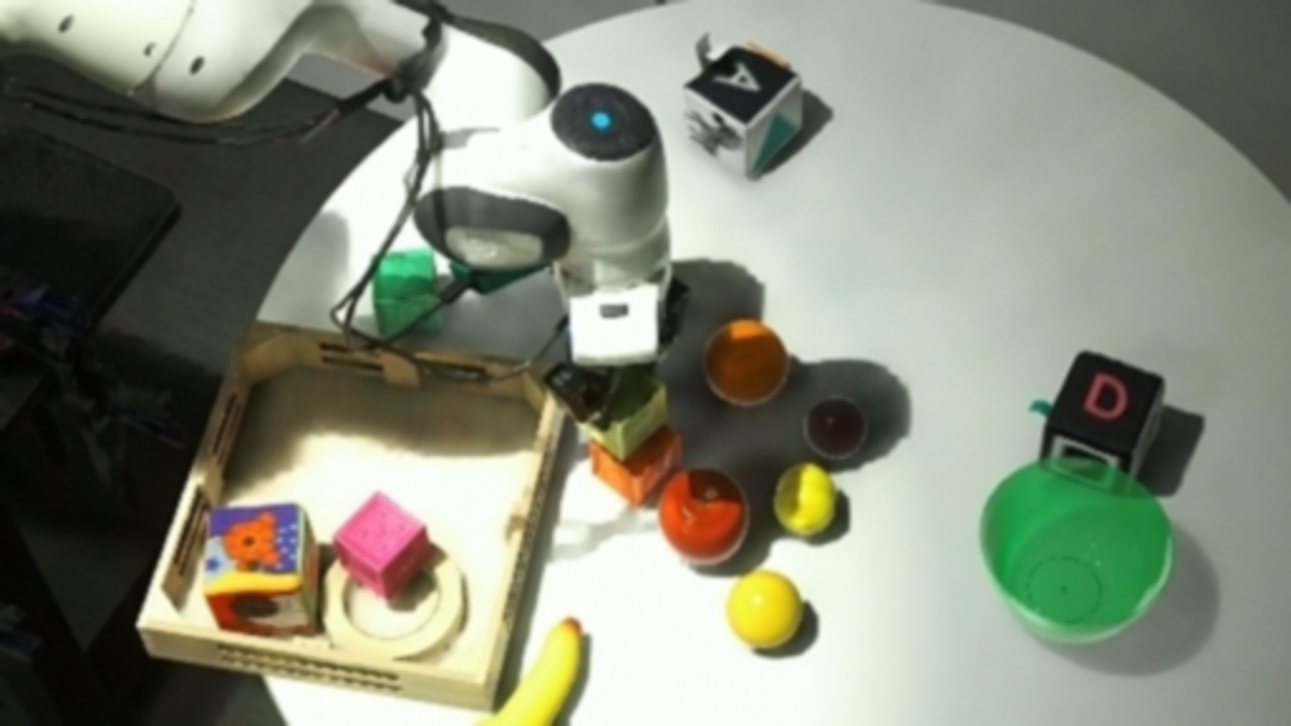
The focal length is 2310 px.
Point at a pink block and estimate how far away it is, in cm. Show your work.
Position in the image: (369, 540)
Endpoints: (353, 515), (413, 575)
Apparent size = √((413 - 353)² + (575 - 515)²) = 85 px
Actual size ≈ 7.0 cm
Depth = focal length × actual size / apparent size = 2310 × 7.0 / 85 = 190.2 cm
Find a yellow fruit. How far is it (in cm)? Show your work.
Position in the image: (762, 598)
Endpoints: (764, 569), (764, 647)
Apparent size = 647 - 569 = 78 px
Actual size ≈ 6.1 cm
Depth = focal length × actual size / apparent size = 2310 × 6.1 / 78 = 180.7 cm
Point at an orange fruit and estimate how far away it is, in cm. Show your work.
Position in the image: (729, 364)
Endpoints: (716, 332), (776, 392)
Apparent size = √((776 - 716)² + (392 - 332)²) = 85 px
Actual size ≈ 7.1 cm
Depth = focal length × actual size / apparent size = 2310 × 7.1 / 85 = 193.0 cm
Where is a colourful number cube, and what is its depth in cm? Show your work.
Position in the image: (281, 540)
Endpoints: (260, 504), (260, 632)
Apparent size = 632 - 504 = 128 px
Actual size ≈ 10.3 cm
Depth = focal length × actual size / apparent size = 2310 × 10.3 / 128 = 185.9 cm
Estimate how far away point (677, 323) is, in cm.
179.3
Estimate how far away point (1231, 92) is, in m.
2.311
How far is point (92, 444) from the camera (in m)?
2.052
